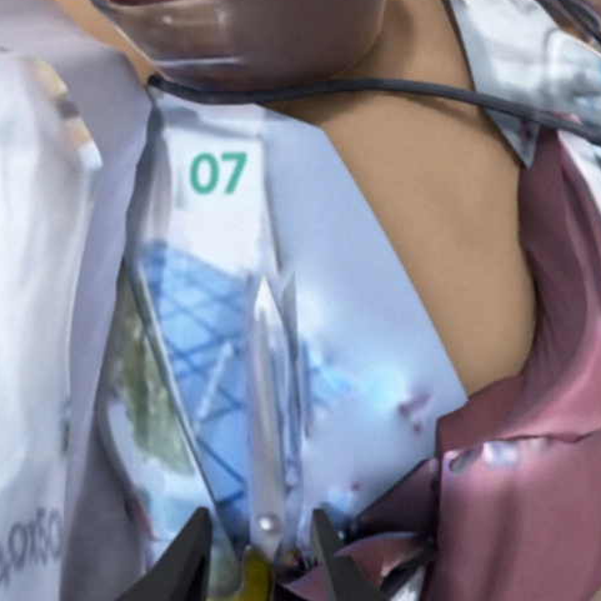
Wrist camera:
The camera sees the maroon fabric scrap located at (571, 296) at a depth of 85mm.
Going straight from the maroon fabric scrap located at (571, 296) to the yellow handled scissors located at (281, 397) covers 94mm.
The distance of the surface at (145, 304) from the surface at (541, 184) is about 149mm.
A straight line from the surface at (412, 497) to the surface at (515, 481) would be 31mm long.
